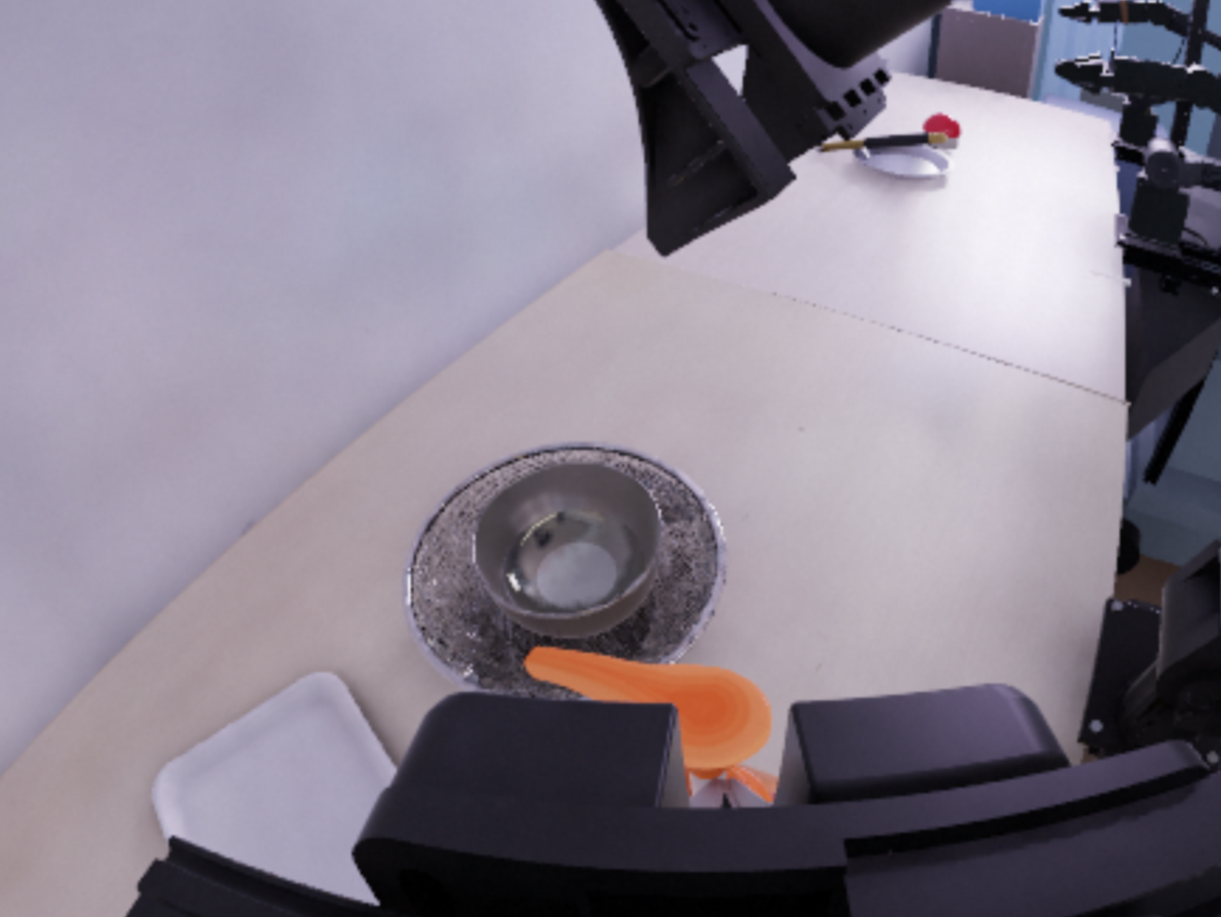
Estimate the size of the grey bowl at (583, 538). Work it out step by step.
Actual size ≈ 13.4 cm
Edge pixels: (469, 549), (660, 549)
Size in the image = 660 - 469 = 191 px
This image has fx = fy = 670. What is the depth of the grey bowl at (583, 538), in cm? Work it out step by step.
Distance from the camera = focal length × actual size / size in the image = 670 × 13.4 / 191 = 47.0 cm
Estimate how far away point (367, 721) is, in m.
0.385
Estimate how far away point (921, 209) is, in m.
1.041
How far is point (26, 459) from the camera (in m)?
0.304
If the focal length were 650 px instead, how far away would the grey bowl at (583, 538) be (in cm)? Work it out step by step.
Distance from the camera = focal length × actual size / size in the image = 650 × 13.4 / 191 = 45.6 cm
